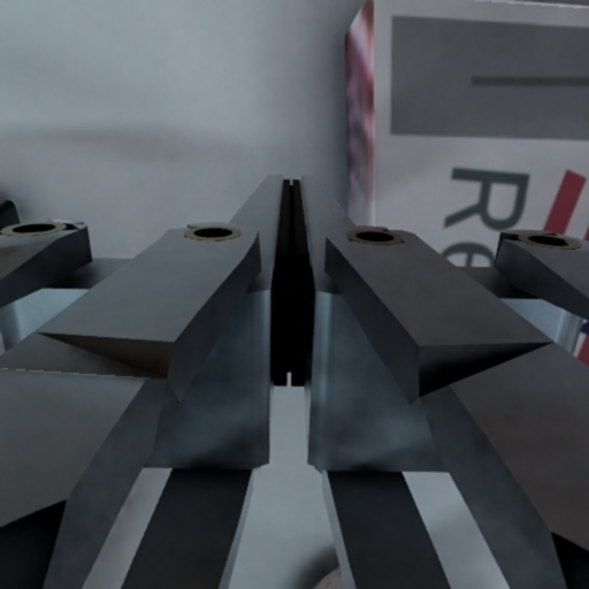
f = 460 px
Before grasping the spot at 136,491, what lateral and vertical alignment move is needed? Write numbers in words. seven centimetres to the left and twelve centimetres down
Left/right offset of the spot at 403,73 with respect to the end effector? Write numbers in words. four centimetres to the right
How much farther forward along the tool axis is the spot at 136,491 than the fingertips? Write numbers in words. two centimetres
Advance the TCP 4 centimetres along its approach direction: would it remain short of the spot at 264,548? no
